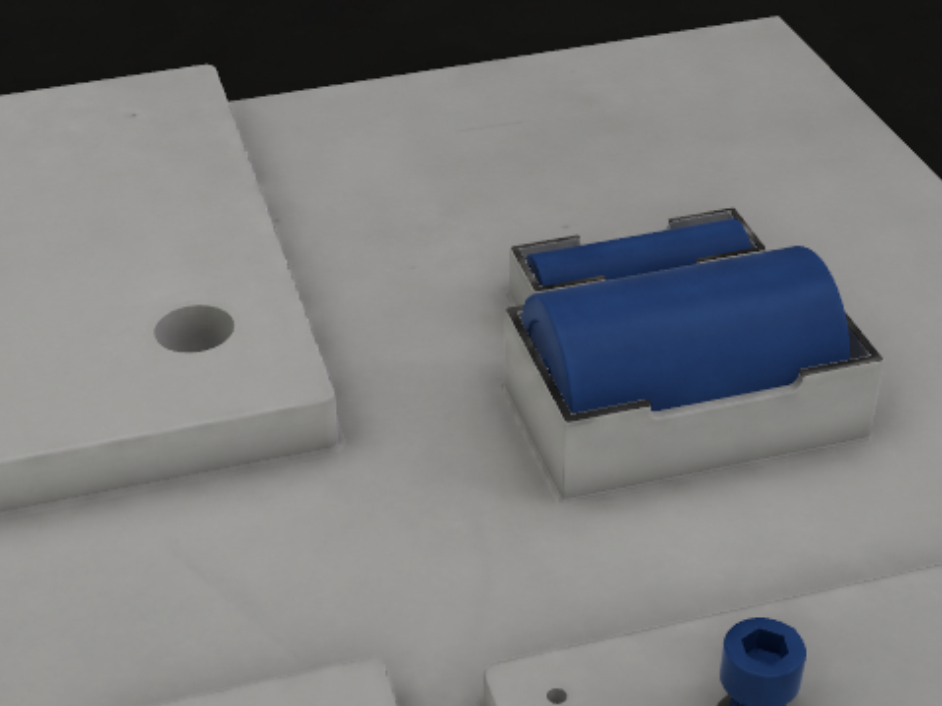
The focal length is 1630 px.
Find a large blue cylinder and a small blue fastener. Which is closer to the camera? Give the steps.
Large blue cylinder: pixel (632, 356), depth ≈ 31.0 cm
Small blue fastener: pixel (771, 653), depth ≈ 25.9 cm
Depths: 25.9 < 31.0
Answer: small blue fastener
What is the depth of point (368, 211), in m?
0.404
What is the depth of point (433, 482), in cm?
32.6
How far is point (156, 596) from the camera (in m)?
0.305
